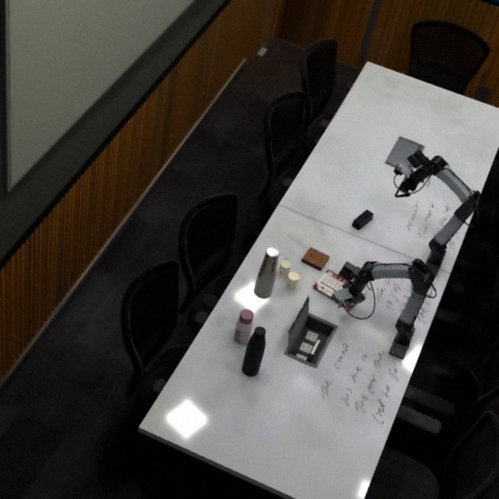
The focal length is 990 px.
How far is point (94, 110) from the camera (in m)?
4.57
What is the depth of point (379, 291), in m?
4.60
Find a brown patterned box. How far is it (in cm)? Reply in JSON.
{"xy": [311, 260], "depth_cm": 464.1}
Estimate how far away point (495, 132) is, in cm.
565.9
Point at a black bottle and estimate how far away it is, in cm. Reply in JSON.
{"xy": [254, 363], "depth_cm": 406.0}
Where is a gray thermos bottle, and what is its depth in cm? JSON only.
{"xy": [267, 267], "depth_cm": 432.1}
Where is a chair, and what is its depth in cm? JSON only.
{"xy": [157, 286], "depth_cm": 425.0}
